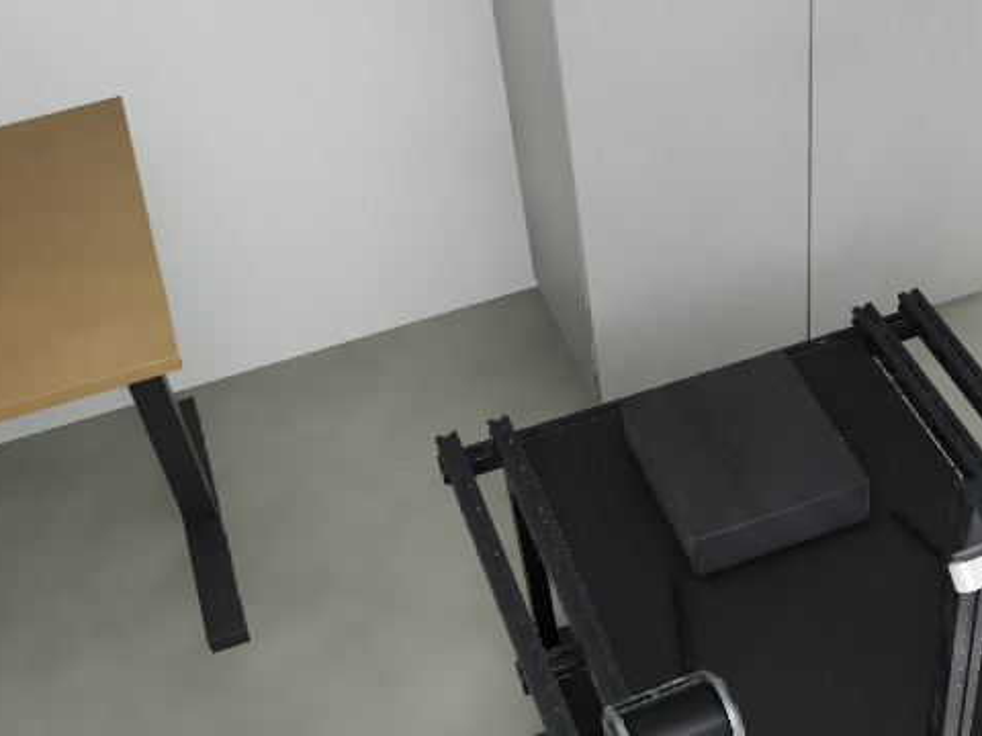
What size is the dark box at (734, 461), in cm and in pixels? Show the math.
Actual size ≈ 24.1 cm
Edge pixels: (652, 490), (834, 428)
Apparent size = √((834 - 652)² + (490 - 428)²) = 192 px
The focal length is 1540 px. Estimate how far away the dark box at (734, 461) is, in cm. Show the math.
Depth = focal length · actual size / apparent size = 1540 · 24.1 / 192 = 193.3 cm
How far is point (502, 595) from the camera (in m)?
1.841
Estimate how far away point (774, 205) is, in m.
2.866
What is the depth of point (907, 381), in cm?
204.3
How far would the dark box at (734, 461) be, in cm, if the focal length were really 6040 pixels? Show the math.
Depth = focal length · actual size / apparent size = 6040 · 24.1 / 192 = 758.1 cm
